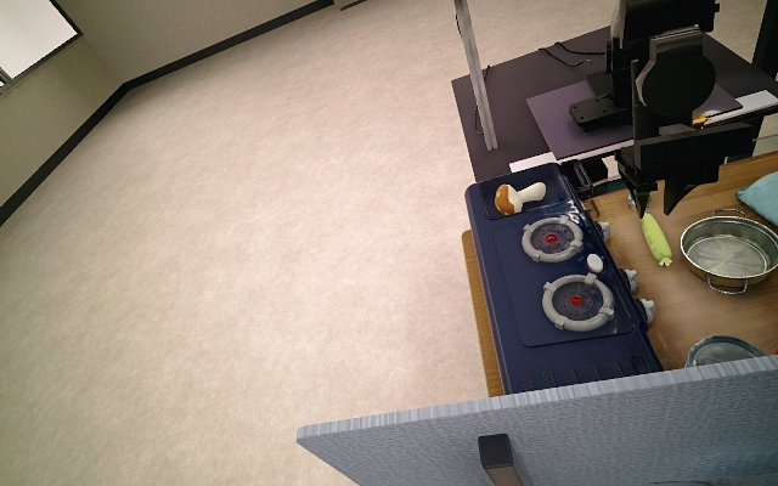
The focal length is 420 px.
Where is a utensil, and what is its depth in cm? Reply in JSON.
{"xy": [660, 244], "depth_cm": 56.3}
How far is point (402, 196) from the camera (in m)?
1.974
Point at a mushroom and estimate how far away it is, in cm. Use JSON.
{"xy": [508, 204], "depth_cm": 66.8}
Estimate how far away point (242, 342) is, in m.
1.703
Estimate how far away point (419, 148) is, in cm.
219.1
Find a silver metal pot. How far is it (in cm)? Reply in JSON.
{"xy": [715, 249], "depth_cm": 54.9}
